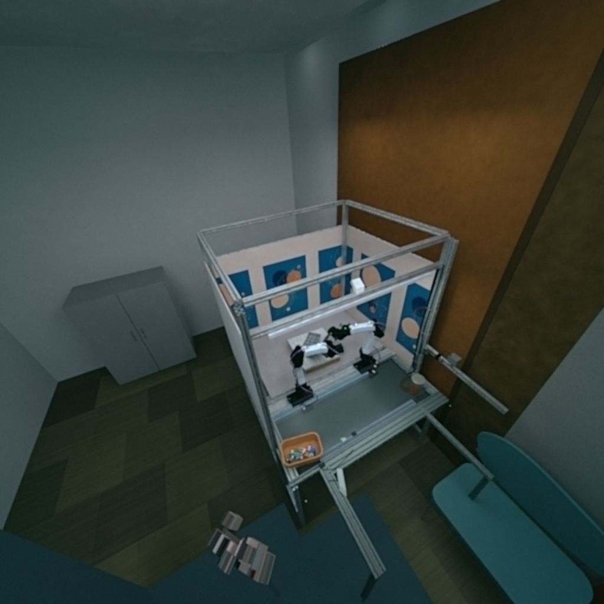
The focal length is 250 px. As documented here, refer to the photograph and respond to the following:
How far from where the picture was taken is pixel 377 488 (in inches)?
80.90

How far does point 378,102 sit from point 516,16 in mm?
801

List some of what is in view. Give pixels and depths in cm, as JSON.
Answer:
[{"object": "orange tray", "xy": [294, 456], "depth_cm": 154.8}, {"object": "chair", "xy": [535, 577], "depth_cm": 131.7}]

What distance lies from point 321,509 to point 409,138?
8.952 ft

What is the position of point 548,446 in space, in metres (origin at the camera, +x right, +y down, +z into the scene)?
(1.384, 0.814, 1.417)

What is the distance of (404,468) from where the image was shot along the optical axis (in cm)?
216.0

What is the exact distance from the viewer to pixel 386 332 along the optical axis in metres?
2.24

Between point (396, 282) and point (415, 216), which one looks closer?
point (396, 282)

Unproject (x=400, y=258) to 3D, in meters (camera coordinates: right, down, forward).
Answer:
(0.712, -0.319, 1.828)

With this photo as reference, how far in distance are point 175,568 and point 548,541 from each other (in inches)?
92.48

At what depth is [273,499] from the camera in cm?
203.8

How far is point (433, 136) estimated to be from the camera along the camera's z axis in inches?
57.16

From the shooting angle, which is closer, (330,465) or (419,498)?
(330,465)

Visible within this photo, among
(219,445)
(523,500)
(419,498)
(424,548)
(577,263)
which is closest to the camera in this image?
(577,263)

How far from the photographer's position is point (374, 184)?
1.97 m

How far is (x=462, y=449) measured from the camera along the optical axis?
5.051ft

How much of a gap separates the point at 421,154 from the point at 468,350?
129.5cm

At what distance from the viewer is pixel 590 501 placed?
1311 millimetres
